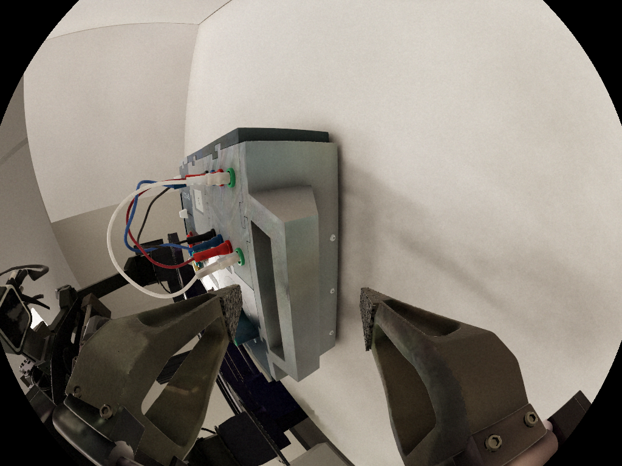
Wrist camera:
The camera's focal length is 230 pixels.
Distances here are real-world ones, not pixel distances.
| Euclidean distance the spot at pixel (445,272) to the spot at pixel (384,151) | 87 mm |
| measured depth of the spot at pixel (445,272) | 122 mm |
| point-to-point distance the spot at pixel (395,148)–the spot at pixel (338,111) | 59 mm |
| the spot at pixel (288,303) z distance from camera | 116 mm |
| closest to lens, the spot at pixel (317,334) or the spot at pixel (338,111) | the spot at pixel (317,334) |
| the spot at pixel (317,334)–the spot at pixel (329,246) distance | 71 mm |
